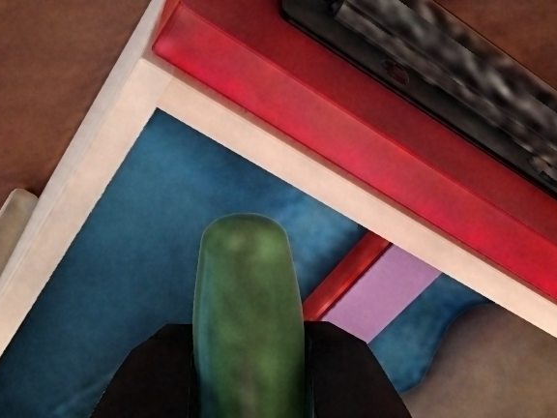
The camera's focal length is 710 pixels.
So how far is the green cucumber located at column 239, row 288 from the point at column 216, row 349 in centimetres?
approximately 1.2 cm
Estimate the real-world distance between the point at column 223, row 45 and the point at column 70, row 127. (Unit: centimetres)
approximately 11.3 cm
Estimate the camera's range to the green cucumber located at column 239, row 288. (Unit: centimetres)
approximately 11.2 cm
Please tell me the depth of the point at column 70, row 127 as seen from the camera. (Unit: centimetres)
approximately 19.9 cm
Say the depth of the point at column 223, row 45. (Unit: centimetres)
approximately 9.8 cm
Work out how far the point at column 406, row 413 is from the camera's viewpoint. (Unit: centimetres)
approximately 11.1 cm
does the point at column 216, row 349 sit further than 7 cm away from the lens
yes
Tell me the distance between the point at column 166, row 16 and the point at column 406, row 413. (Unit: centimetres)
approximately 7.0 cm
